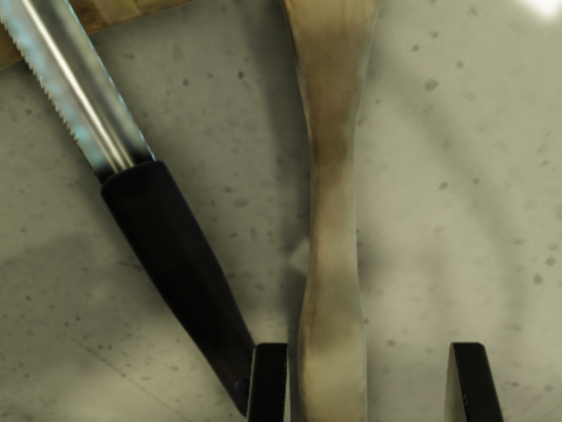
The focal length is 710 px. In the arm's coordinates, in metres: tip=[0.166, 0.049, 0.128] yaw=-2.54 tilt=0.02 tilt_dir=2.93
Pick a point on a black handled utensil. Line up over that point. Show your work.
Black handled utensil: pixel (98, 121)
Going straight down, the gripper lands at: (354, 194)
Error right in the picture ≈ -0.075 m
Error up in the picture ≈ 0.023 m
Picture right, in the arm's axes = (cos(yaw), sin(yaw)) = (cos(-2.54), sin(-2.54)) = (-0.824, -0.566)
Picture up, in the arm's axes = (-sin(yaw), cos(yaw)) = (0.566, -0.824)
Move = error right × picture right + error up × picture up = -0.075 × (-0.824, -0.566) + 0.023 × (0.566, -0.824) = (0.075, 0.023) m
New position = tip + move = (0.166, 0.049) + (0.075, 0.023) = (0.241, 0.072) m
Distance to move = √(0.075² + 0.023²) = 0.078 m
Lined up before the move (within 0.02 m)? 0.078 ≥ 0.02, so no
